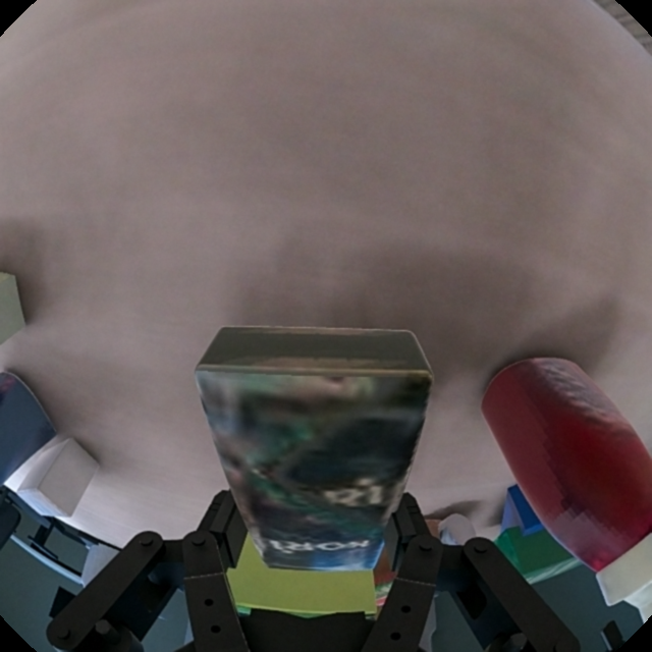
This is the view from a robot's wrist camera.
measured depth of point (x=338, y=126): 9.6 cm
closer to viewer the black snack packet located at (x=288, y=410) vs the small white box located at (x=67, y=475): the black snack packet
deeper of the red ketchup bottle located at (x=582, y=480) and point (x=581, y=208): point (x=581, y=208)
